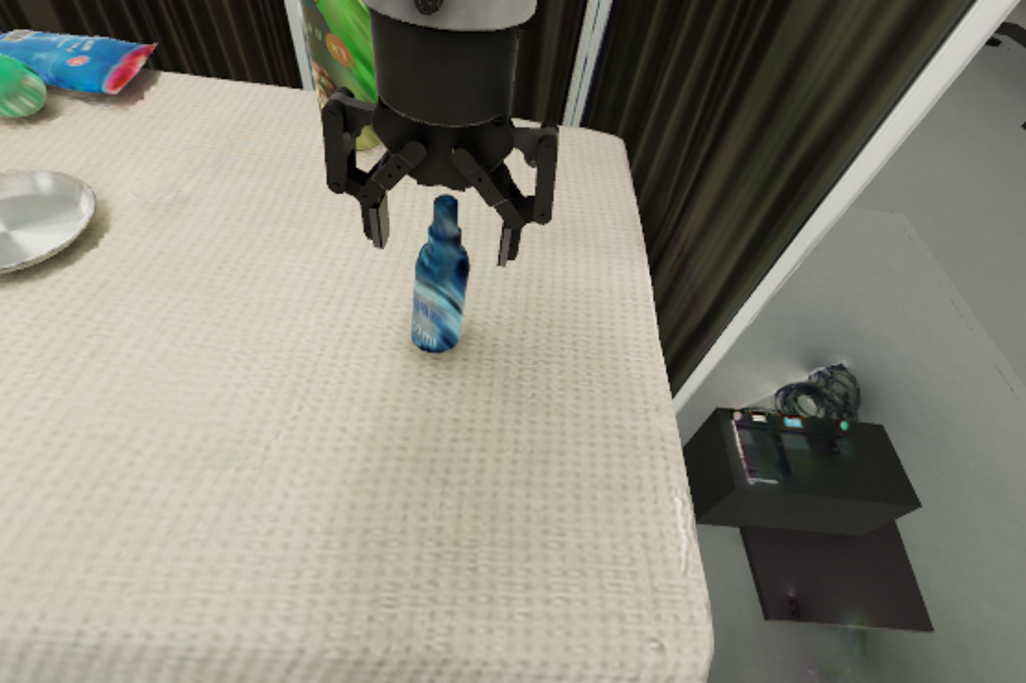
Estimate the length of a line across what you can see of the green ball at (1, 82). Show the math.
Real size ≈ 6.1 cm
Endpoints: (1, 55), (1, 116)
Size in the image = 116 − 55 = 61 px
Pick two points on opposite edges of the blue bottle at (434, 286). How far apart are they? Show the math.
Real size ≈ 4.1 cm
Endpoints: (413, 283), (466, 291)
Size in the image = √((466 − 413)² + (291 − 283)²) = 54 px
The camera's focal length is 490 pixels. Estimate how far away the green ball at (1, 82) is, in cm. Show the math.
Distance from the camera = focal length × real size ÷ size in the image = 490 × 6.1 ÷ 61 = 49.0 cm
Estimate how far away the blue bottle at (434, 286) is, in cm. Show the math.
Distance from the camera = focal length × real size ÷ size in the image = 490 × 4.1 ÷ 54 = 37.2 cm
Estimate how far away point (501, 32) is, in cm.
23.1
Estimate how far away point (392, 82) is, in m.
0.24
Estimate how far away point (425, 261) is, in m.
0.36
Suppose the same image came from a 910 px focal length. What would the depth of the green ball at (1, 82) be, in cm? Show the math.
Distance from the camera = focal length × real size ÷ size in the image = 910 × 6.1 ÷ 61 = 91.0 cm
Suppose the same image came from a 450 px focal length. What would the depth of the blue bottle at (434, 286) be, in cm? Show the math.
Distance from the camera = focal length × real size ÷ size in the image = 450 × 4.1 ÷ 54 = 34.2 cm
